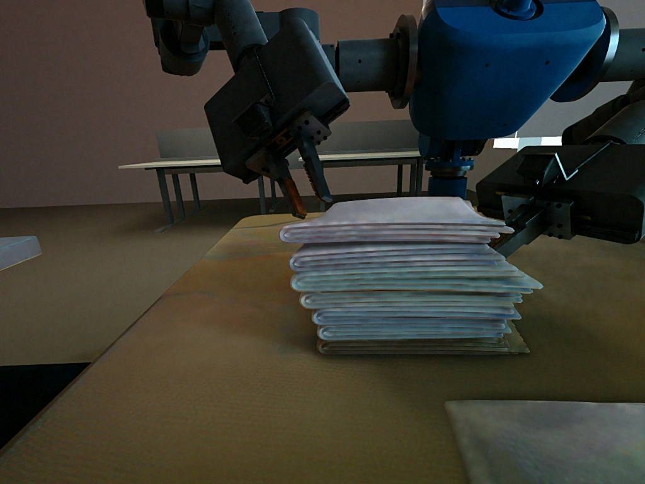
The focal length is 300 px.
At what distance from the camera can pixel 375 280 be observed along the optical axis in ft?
0.636

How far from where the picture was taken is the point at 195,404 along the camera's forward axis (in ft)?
0.592

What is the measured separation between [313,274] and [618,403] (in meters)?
0.180

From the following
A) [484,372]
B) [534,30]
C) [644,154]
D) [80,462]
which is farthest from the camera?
[534,30]

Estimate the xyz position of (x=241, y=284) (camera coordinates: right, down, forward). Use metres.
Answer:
(-0.089, 0.047, 0.335)

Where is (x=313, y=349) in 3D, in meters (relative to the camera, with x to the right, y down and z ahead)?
(-0.006, 0.079, 0.225)

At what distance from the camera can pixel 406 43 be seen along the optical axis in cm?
55.9

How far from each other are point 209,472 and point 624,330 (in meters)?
0.300

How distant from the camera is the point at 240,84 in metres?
0.300

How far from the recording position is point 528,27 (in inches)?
19.88

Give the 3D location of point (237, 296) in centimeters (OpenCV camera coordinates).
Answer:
(-8.6, 5.5, 30.9)

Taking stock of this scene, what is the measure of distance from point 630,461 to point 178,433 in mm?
212

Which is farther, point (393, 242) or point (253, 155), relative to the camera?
point (253, 155)

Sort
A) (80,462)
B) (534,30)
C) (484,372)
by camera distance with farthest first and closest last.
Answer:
(534,30), (484,372), (80,462)

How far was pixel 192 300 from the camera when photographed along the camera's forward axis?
11.95 inches

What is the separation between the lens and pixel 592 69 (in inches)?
22.83

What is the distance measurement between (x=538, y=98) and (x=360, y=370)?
690mm

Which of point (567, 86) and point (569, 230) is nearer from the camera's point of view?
point (569, 230)

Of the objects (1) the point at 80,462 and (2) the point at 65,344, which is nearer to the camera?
(1) the point at 80,462

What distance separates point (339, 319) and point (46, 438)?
0.569 ft

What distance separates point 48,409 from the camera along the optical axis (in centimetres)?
18.1

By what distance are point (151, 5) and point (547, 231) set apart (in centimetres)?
46.1

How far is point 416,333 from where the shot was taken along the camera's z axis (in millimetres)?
207
